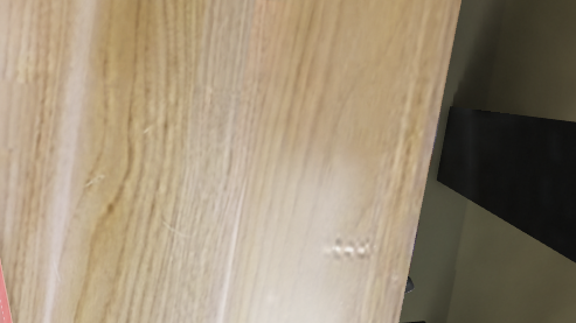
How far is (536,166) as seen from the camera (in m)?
0.840

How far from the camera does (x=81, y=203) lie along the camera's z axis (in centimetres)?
42.0

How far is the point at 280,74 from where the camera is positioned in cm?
41.3

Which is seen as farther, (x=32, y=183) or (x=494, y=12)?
(x=494, y=12)

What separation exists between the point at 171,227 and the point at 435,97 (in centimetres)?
17.9

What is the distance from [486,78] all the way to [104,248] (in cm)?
100.8

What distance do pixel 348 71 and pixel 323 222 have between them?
93 mm

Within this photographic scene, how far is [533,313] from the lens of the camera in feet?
4.381

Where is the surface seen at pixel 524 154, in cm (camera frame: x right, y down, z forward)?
(29.9, -0.9, 88.7)

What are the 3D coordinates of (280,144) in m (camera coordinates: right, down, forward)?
(-0.004, -0.011, 0.418)

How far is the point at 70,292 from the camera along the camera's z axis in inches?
16.76

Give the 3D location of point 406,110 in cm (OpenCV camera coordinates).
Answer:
(7.1, -3.1, 41.7)

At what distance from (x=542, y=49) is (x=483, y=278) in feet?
1.445

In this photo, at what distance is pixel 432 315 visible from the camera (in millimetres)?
1333

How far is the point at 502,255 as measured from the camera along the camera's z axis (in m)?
1.322

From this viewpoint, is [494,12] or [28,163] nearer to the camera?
[28,163]

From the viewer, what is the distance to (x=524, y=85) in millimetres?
1288

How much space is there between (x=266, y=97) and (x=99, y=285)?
15.7 cm

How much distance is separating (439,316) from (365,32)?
3.361 ft

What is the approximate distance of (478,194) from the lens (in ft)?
3.424
